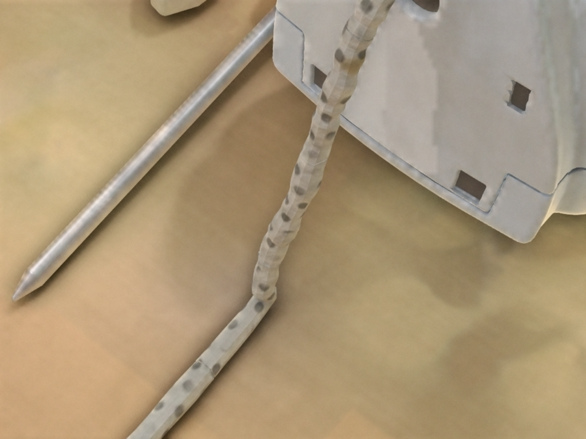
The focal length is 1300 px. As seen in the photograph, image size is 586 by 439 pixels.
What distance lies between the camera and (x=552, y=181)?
0.299m

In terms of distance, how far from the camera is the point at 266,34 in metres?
0.372

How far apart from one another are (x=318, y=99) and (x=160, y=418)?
0.087m

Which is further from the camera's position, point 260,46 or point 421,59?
point 260,46

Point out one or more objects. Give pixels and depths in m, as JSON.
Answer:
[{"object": "speckled cord", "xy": [268, 255], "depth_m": 0.315}]

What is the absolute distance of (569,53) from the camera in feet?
0.934

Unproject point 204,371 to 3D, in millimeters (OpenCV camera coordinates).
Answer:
(-22, 37, 317)

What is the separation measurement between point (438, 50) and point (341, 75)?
3.3cm

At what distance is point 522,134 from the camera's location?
29.4 centimetres

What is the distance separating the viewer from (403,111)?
319mm

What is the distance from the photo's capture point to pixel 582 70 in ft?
0.947

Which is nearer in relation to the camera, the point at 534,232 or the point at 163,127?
the point at 534,232

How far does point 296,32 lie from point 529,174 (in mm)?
74

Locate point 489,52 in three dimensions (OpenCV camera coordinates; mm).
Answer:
(43, -37, 285)

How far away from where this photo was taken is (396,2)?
29.6cm

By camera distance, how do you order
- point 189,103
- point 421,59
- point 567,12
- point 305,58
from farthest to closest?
point 189,103 > point 305,58 > point 421,59 > point 567,12

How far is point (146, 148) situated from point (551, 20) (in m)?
0.123

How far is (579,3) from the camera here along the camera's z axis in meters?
0.280
